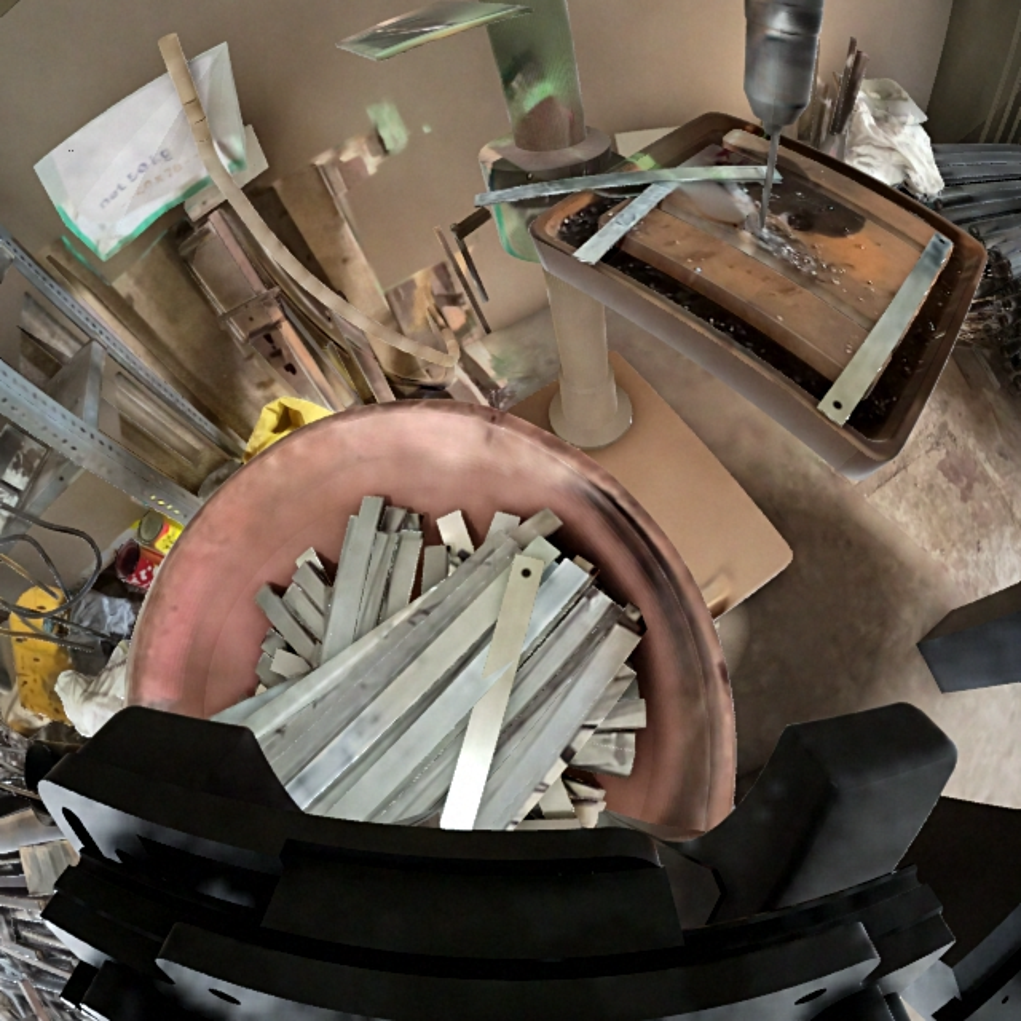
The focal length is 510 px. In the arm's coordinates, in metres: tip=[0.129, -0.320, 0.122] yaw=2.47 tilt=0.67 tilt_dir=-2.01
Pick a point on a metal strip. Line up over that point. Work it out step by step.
Metal strip: at (508, 779)
Spot straight below the gripper: (567, 763)
Error right in the picture ≈ -0.036 m
Error up in the picture ≈ -0.009 m
Picture right, in the arm's axes = (cos(yaw), sin(yaw)) = (cos(2.47), sin(2.47)) = (-0.783, 0.622)
Picture up, in the arm's axes = (-sin(yaw), cos(yaw)) = (-0.622, -0.783)
Move = error right × picture right + error up × picture up = -0.036 × (-0.783, 0.622) + (-0.009) × (-0.622, -0.783) = (0.034, -0.015) m
New position = tip + move = (0.129, -0.320) + (0.034, -0.015) = (0.163, -0.335) m
Distance to move = √(0.034² + (-0.015)²) = 0.037 m
Lined up before moving (within 0.02 m)? 0.037 ≥ 0.02, so no
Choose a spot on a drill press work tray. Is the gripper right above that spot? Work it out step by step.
Drill press work tray: at (785, 354)
Spot straight below the gripper: (567, 763)
Error right in the picture ≈ 0.168 m
Error up in the picture ≈ 0.256 m
Picture right, in the arm's axes = (cos(yaw), sin(yaw)) = (cos(2.47), sin(2.47)) = (-0.783, 0.622)
Picture up, in the arm's axes = (-sin(yaw), cos(yaw)) = (-0.622, -0.783)
Move = error right × picture right + error up × picture up = 0.168 × (-0.783, 0.622) + 0.256 × (-0.622, -0.783) = (-0.291, -0.096) m
New position = tip + move = (0.129, -0.320) + (-0.291, -0.096) = (-0.162, -0.416) m
Distance to move = √((-0.291)² + (-0.096)²) = 0.306 m
Lined up (within 0.02 m)? 0.306 ≥ 0.02, so no
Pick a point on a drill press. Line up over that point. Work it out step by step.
Drill press: at (766, 80)
Spot straight below the gripper: (567, 763)
Error right in the picture ≈ 0.154 m
Error up in the picture ≈ 0.337 m
Picture right, in the arm's axes = (cos(yaw), sin(yaw)) = (cos(2.47), sin(2.47)) = (-0.783, 0.622)
Picture up, in the arm's axes = (-sin(yaw), cos(yaw)) = (-0.622, -0.783)
Move = error right × picture right + error up × picture up = 0.154 × (-0.783, 0.622) + 0.337 × (-0.622, -0.783) = (-0.330, -0.168) m
New position = tip + move = (0.129, -0.320) + (-0.330, -0.168) = (-0.201, -0.488) m
Distance to move = √((-0.330)² + (-0.168)²) = 0.370 m
Lined up before moving (within 0.02 m)? 0.370 ≥ 0.02, so no
